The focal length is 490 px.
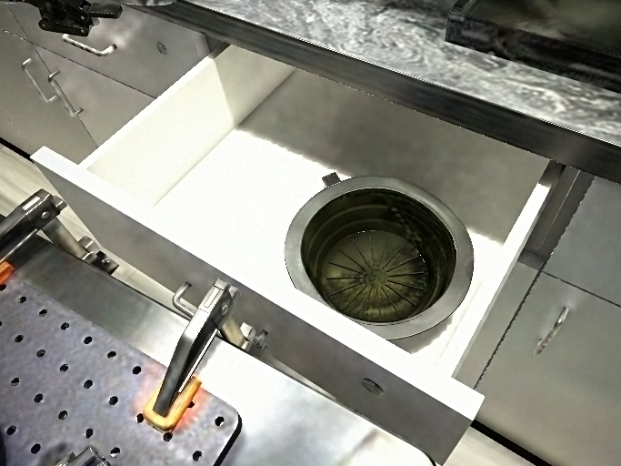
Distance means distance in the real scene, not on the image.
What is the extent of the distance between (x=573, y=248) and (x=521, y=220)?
4.40 inches

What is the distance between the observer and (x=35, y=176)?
1.603 m

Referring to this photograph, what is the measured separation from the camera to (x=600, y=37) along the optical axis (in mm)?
411

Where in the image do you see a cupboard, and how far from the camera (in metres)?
(94, 101), 0.971 metres

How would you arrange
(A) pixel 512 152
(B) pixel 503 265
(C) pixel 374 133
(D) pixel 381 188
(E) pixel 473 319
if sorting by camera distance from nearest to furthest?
(E) pixel 473 319
(B) pixel 503 265
(D) pixel 381 188
(A) pixel 512 152
(C) pixel 374 133

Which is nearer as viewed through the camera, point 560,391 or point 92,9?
point 92,9

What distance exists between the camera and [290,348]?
456 millimetres

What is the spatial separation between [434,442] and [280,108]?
50.2 cm

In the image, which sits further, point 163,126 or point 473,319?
point 163,126

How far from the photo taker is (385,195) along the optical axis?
539 millimetres

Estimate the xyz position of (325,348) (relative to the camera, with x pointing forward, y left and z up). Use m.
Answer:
(0.391, -0.012, -0.092)

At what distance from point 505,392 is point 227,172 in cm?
60.5

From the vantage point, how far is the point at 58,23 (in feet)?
2.007

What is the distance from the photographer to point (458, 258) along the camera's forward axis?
0.484m

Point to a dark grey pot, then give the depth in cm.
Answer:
(410, 280), 53.3 cm

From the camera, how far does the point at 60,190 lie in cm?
53.7

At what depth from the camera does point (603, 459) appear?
2.667 ft

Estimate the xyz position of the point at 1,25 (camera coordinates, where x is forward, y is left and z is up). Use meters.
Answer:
(0.966, 0.598, 0.400)

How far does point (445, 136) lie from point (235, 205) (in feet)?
0.975
